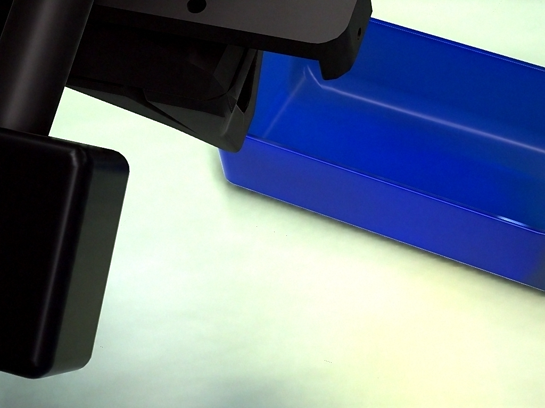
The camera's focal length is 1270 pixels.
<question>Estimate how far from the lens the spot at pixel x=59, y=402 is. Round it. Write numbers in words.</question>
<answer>Forty-two centimetres.</answer>
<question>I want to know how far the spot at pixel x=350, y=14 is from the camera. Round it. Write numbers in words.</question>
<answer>Twenty-four centimetres.</answer>
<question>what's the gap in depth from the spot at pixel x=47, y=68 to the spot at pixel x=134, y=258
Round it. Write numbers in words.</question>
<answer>Twenty-three centimetres.</answer>
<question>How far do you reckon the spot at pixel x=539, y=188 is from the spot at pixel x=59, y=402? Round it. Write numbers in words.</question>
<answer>Nineteen centimetres.</answer>
